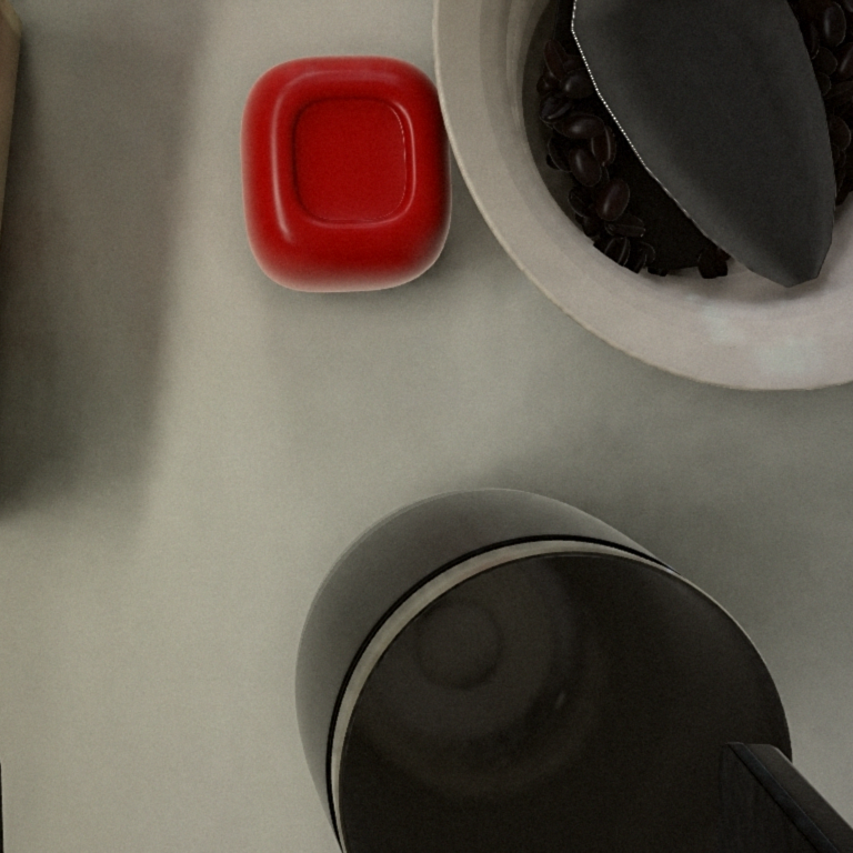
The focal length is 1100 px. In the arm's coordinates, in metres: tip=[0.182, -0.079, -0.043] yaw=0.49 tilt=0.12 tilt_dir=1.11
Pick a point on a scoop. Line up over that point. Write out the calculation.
Scoop: pixel (716, 142)
Where the gripper would land: (340, 694)
Error right in the image ≈ 0.093 m
Error up in the image ≈ 0.111 m
Image right, in the arm's axes = (cos(yaw), sin(yaw)) = (cos(0.49), sin(0.49)) = (0.882, 0.471)
Image up, in the arm's axes = (-sin(yaw), cos(yaw)) = (-0.471, 0.882)
Move = error right × image right + error up × image up = 0.093 × (0.882, 0.471) + 0.111 × (-0.471, 0.882) = (0.030, 0.142) m
New position = tip + move = (0.182, -0.079) + (0.030, 0.142) = (0.212, 0.063) m
Length of the move = √(0.030² + 0.142²) = 0.145 m
Lined up before moving (within 0.02 m)? 0.145 ≥ 0.02, so no
